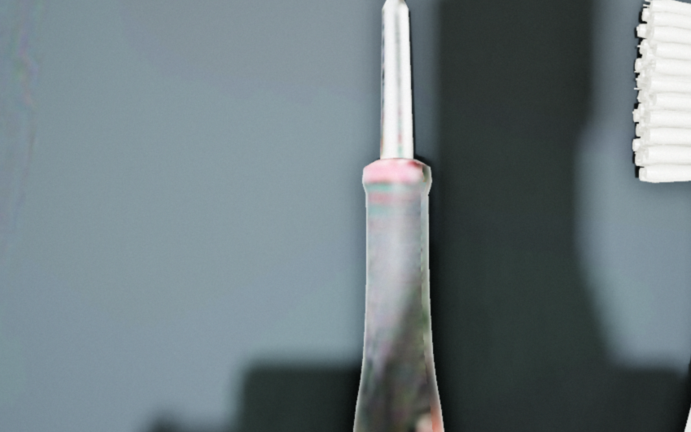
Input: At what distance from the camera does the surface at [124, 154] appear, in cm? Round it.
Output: 15 cm
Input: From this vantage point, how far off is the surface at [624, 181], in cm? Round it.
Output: 14 cm
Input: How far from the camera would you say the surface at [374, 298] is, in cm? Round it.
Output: 13 cm
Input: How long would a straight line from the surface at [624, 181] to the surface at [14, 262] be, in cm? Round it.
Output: 10 cm
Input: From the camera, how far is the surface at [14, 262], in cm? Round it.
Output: 14 cm
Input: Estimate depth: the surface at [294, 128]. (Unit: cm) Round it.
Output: 14 cm
